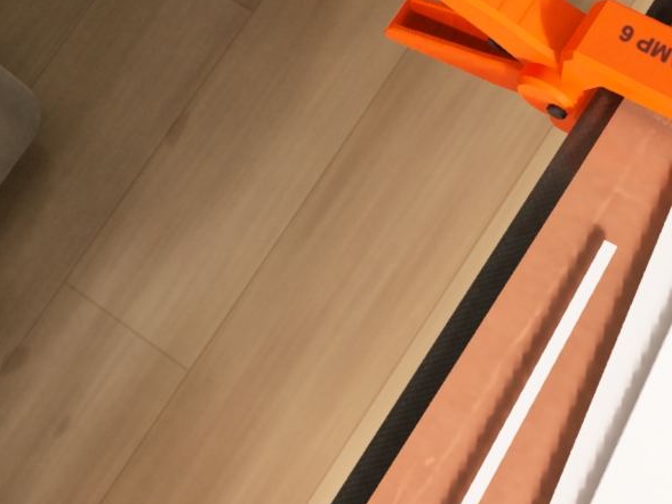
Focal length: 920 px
### Please compare the thin white strip at pixel 562,333 and the spot at 464,231 and say which is nearer to the camera. Return JSON.
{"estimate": "thin white strip at pixel 562,333"}

### Distance of the spot at 382,386 from the lens in meters? Return JSON.
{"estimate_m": 0.994}

### Estimate the camera's range to the spot at 322,9. Report lengths in meters. Return JSON.
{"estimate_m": 1.096}

### farther from camera: the spot at 620,338 or the spot at 100,240? Return JSON.
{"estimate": "spot at 100,240"}

